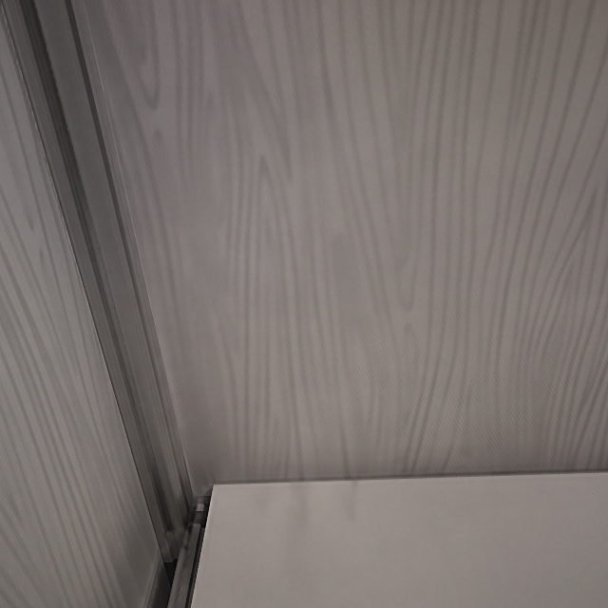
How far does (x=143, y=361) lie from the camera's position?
0.442 m

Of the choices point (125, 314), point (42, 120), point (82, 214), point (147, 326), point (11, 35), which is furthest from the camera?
point (147, 326)

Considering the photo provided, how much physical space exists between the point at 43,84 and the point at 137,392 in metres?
0.230

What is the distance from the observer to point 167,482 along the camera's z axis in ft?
1.668

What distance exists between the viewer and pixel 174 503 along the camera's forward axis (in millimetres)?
523

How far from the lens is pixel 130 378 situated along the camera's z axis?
0.455m

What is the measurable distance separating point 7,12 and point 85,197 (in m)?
0.109

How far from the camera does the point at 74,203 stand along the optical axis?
37.8 centimetres

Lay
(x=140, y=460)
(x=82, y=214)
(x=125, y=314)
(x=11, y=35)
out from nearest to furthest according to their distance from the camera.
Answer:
(x=11, y=35)
(x=82, y=214)
(x=125, y=314)
(x=140, y=460)

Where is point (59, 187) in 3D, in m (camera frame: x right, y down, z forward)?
(-0.155, -0.074, 0.372)

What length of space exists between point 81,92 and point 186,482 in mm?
352

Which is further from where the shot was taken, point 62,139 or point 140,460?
point 140,460

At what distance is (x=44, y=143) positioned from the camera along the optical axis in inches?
14.09

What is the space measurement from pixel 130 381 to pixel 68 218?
0.139 m

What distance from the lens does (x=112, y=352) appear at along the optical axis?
0.438m

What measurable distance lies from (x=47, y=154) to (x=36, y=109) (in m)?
0.027

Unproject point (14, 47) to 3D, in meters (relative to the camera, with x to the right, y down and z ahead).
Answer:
(-0.163, -0.145, 0.331)

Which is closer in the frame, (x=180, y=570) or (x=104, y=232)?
(x=104, y=232)

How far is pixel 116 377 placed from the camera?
450mm

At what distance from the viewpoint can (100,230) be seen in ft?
1.269

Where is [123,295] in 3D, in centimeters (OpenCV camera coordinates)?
(-12.7, -0.6, 41.2)

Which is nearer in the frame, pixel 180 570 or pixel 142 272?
pixel 142 272

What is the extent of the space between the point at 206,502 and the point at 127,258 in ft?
0.889
